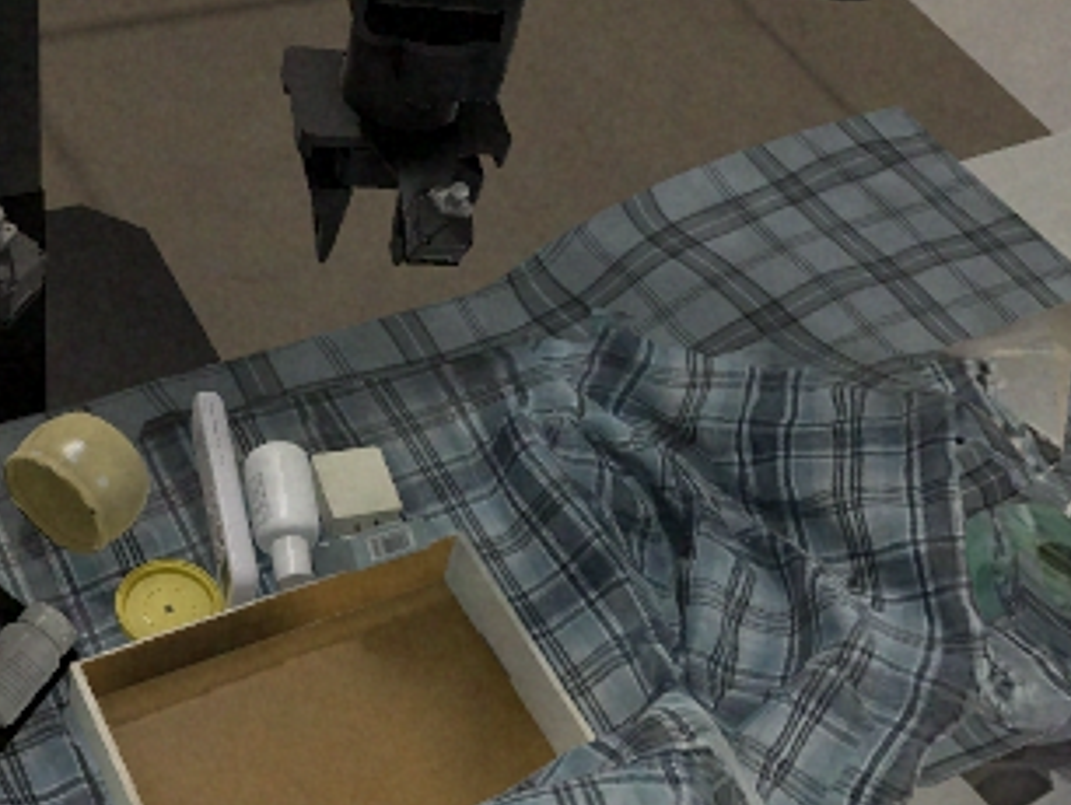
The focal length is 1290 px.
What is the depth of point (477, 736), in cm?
73.8
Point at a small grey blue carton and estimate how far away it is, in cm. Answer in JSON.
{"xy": [351, 547], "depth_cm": 72.0}
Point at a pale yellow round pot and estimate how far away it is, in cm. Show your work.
Location: (82, 481)
Opposite edges: (31, 434), (125, 528)
Span in pixels = √((125 − 31)² + (528 − 434)²) = 133 px
True span ≈ 7.2 cm
Distance = focal length × true span / span in pixels = 1290 × 7.2 / 133 = 69.8 cm
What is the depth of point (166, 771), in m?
0.687
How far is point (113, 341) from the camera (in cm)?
149.0
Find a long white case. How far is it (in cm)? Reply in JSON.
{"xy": [236, 572], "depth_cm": 71.8}
